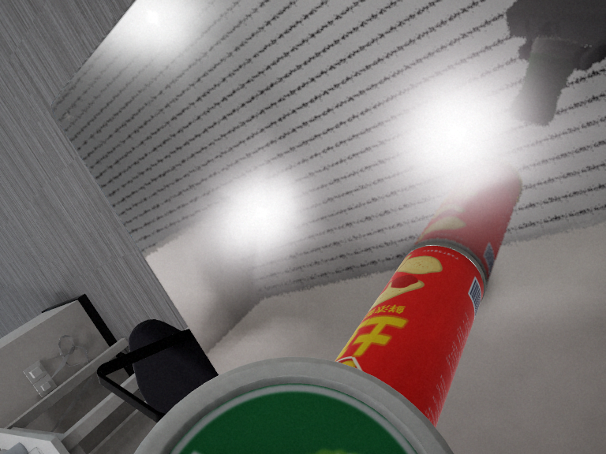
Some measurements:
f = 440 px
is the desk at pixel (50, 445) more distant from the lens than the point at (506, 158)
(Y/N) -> Y
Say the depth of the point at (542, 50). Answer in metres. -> 0.255 m
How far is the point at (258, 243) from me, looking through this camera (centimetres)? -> 45.1 cm
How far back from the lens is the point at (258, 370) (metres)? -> 0.073 m
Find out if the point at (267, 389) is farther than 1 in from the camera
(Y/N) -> Y
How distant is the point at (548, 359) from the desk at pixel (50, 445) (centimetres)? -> 174.7 cm
